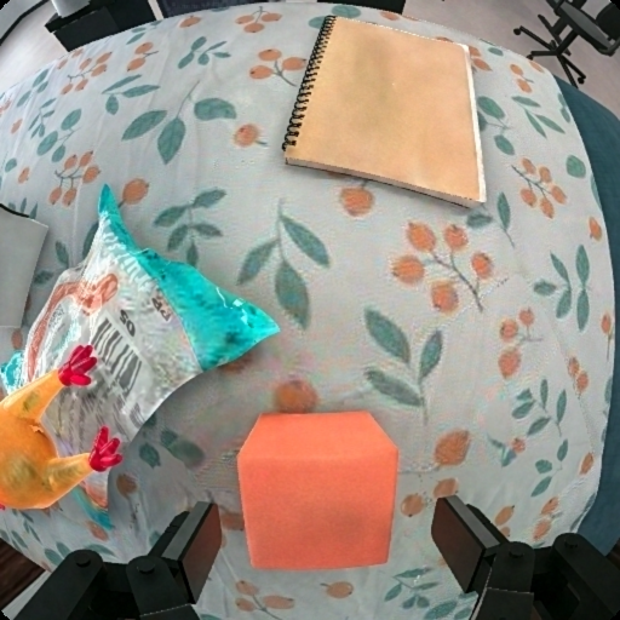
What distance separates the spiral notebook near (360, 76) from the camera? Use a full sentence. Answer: Along the camera's viewing axis, the spiral notebook near (360, 76) is 19.0 cm out.
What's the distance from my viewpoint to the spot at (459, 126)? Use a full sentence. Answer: From the lens, the spot at (459, 126) is about 18.9 cm away.
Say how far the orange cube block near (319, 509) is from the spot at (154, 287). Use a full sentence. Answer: The real-world distance between the orange cube block near (319, 509) and the spot at (154, 287) is approximately 14.2 cm.
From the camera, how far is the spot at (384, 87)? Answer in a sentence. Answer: The distance from the camera to the spot at (384, 87) comes out to 19.2 cm.
